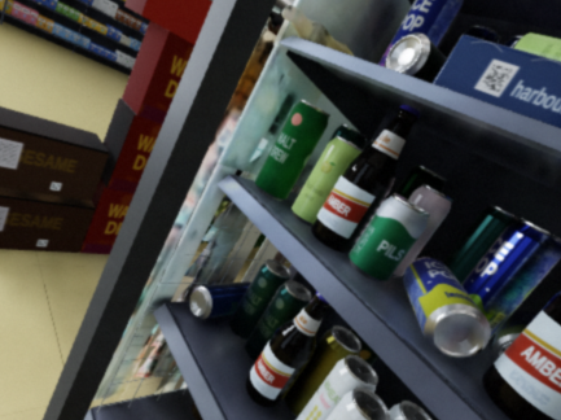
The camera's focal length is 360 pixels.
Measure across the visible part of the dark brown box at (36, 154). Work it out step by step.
Actual size ≈ 29.2 cm
Edge pixels: (28, 191), (45, 119)
Size in the image = sqrt((45 - 28)^2 + (191 - 119)^2) = 74 px
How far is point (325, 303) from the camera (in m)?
0.56
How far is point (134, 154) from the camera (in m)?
1.46
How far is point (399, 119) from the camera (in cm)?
49.3
